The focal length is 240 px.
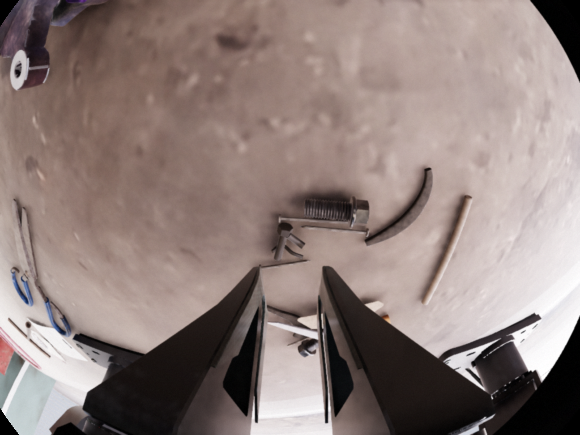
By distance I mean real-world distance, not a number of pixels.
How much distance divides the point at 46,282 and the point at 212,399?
0.919 feet

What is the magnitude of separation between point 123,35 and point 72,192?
0.323 feet

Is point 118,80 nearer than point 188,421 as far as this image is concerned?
No

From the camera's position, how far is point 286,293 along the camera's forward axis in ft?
0.457

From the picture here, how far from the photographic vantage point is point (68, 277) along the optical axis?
0.147 meters

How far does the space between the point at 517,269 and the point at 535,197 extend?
0.239 ft

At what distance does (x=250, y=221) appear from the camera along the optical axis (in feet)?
0.375

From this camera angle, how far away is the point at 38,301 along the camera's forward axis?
0.604ft

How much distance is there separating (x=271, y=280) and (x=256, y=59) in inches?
4.41

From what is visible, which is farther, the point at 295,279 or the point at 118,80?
the point at 295,279

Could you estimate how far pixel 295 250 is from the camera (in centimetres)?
12.3

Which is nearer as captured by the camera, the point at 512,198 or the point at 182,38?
the point at 182,38

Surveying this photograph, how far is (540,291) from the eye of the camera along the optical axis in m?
0.159

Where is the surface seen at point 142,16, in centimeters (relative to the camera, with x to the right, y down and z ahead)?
(-6.4, -8.7, 6.4)

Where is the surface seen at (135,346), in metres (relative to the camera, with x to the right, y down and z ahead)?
(-0.169, 0.142, 0.197)

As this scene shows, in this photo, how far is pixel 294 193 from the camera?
0.107m

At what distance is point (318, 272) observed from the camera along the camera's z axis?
0.130 metres
